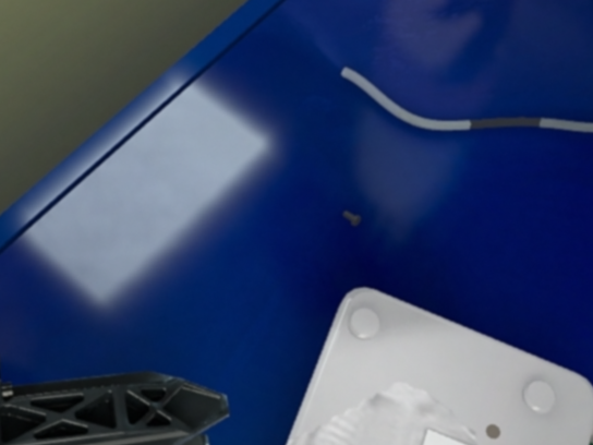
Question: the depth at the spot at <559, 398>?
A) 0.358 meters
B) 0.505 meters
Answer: A

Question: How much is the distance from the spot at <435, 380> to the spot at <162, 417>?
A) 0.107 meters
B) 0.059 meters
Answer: A

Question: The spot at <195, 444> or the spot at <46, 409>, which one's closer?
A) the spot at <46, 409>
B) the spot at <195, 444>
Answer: A

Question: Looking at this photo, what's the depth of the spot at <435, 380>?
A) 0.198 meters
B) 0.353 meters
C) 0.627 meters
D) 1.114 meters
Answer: B

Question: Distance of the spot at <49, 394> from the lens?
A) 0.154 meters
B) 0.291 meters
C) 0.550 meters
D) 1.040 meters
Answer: B

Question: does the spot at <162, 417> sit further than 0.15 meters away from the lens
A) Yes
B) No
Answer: A

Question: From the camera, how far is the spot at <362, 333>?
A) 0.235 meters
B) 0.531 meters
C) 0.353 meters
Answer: C

